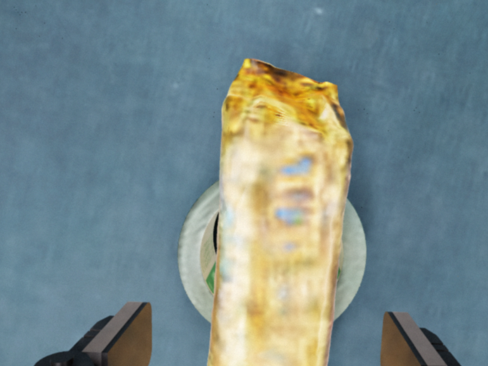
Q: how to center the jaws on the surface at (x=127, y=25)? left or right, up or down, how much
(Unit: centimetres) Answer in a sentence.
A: The planar move that aligns the end effector with the surface at (x=127, y=25) is 8.5 centimeters left and 13.0 centimeters up.
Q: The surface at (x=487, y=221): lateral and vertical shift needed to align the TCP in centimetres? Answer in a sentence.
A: Lining the jaws up with the surface at (x=487, y=221) requires a translation of 13.3 centimeters right and 1.3 centimeters up.
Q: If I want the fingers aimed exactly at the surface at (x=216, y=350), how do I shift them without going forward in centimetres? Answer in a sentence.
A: To aim the arm at the surface at (x=216, y=350), jog it 2.3 centimeters left and 2.7 centimeters down.
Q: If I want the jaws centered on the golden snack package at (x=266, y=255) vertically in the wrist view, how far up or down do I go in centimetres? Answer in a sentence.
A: The end-effector-frame vertical offset from the gripper line to the golden snack package at (x=266, y=255) comes out to 1.7 centimeters up.
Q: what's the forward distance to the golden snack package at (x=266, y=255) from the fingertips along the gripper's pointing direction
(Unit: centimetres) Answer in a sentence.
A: The fingertips would draw even with the golden snack package at (x=266, y=255) after a forward move of 3.3 centimeters.
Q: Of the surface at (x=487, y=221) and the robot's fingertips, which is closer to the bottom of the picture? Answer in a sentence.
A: The robot's fingertips are closer to the bottom edge than the surface at (x=487, y=221).
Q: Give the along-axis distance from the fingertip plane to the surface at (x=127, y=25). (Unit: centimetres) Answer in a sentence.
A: Ignoring sideways offset, the surface at (x=127, y=25) is ahead of the fingertips along the tool axis by 12.5 centimeters.
